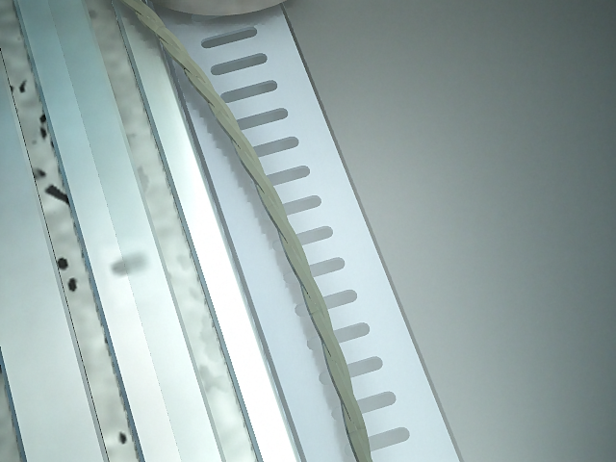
> What's the camera depth reading for the greyish-green cord at 353,410? (Unit: millimetres)
373 mm
> What's the camera depth reading for the surface at 83,392? (Unit: millimetres)
388 mm
> What's the camera depth reading for the surface at 42,10? (Unit: millimetres)
454 mm
> What's the camera depth reading for the surface at 142,451? (Unit: millimetres)
379 mm
